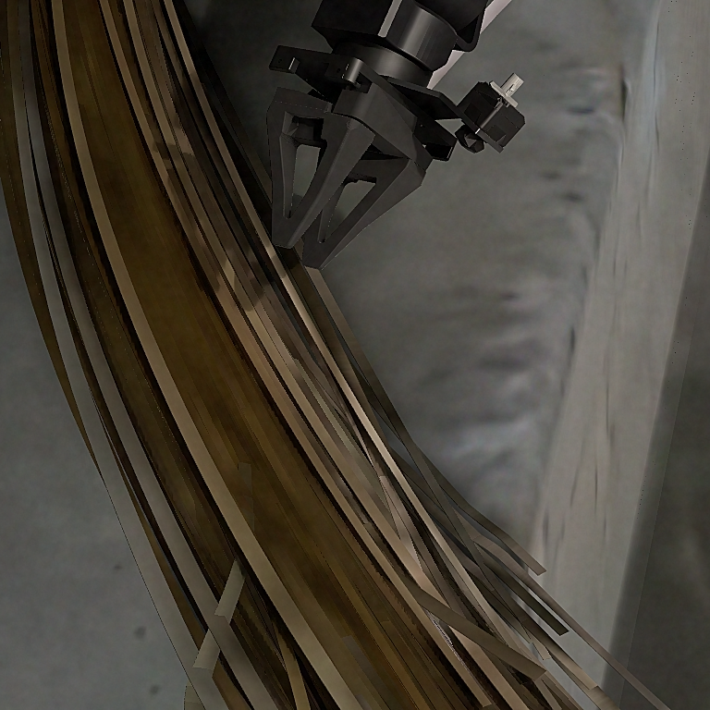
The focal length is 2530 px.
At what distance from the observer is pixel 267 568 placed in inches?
51.58

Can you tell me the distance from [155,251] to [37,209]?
0.08 m

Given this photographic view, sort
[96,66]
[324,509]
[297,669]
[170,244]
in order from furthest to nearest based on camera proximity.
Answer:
[96,66] > [170,244] > [324,509] > [297,669]

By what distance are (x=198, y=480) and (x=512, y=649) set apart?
19.0cm

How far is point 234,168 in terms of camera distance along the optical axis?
1.58m

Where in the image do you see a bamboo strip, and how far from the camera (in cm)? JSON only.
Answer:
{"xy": [279, 604], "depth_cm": 129.4}

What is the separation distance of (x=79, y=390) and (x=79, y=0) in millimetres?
357

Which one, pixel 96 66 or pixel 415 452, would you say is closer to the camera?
pixel 415 452

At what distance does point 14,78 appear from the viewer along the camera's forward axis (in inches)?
62.33

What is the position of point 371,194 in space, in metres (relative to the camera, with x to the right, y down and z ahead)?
(0.009, -0.089, 1.401)

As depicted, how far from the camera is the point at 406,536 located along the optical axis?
1.41 m

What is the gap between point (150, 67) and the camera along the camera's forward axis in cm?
166.2

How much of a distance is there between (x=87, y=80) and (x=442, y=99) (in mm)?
318

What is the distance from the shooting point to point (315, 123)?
138.5 cm

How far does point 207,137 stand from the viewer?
5.279ft

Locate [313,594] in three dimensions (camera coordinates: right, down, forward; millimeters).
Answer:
(-22, 126, 1328)

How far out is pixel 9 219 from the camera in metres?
1.59
